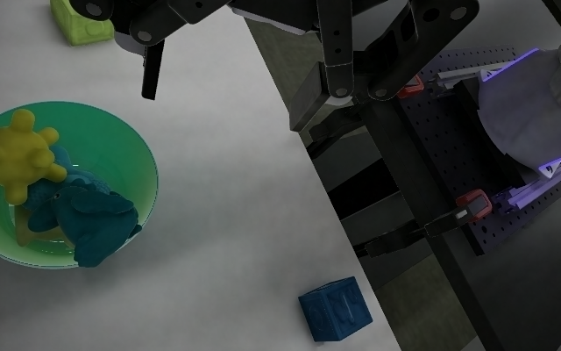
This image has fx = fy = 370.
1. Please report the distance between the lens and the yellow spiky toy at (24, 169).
approximately 0.280m
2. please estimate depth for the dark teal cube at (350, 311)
approximately 0.413m
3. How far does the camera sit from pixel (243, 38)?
approximately 0.584m
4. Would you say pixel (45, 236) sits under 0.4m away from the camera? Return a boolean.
true
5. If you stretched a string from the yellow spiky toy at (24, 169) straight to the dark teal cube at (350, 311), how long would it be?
approximately 0.343m
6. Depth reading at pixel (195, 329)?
approximately 0.384m
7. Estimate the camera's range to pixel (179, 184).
approximately 0.439m
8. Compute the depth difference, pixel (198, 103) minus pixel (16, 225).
approximately 0.178m
